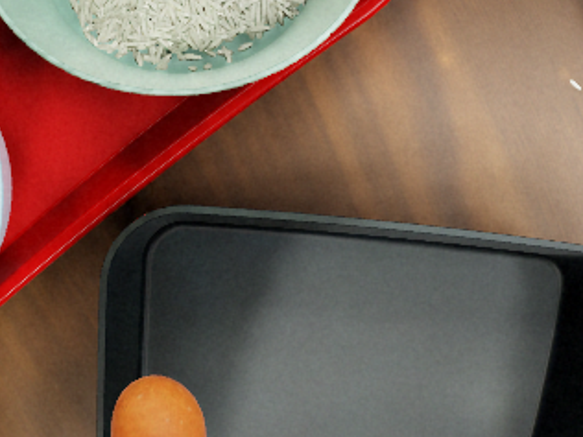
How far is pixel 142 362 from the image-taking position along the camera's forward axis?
223 millimetres

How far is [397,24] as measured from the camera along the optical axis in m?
0.227

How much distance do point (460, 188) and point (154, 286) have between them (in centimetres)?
12.1

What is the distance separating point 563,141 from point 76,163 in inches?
7.40

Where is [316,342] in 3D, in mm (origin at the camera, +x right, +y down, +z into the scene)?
(10, 46, 231)

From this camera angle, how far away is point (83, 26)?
0.666ft

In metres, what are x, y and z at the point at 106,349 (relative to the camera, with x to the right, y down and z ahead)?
(-0.056, 0.039, 0.179)

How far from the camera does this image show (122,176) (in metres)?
0.203

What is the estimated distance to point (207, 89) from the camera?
0.552ft

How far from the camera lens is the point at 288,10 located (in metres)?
0.209

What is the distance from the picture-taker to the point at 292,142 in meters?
0.226

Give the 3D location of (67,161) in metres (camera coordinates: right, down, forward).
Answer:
(-0.078, -0.022, 0.212)

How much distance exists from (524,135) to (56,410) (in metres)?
0.214

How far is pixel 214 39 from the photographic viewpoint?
20.9 centimetres

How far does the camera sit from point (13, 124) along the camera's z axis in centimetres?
20.8
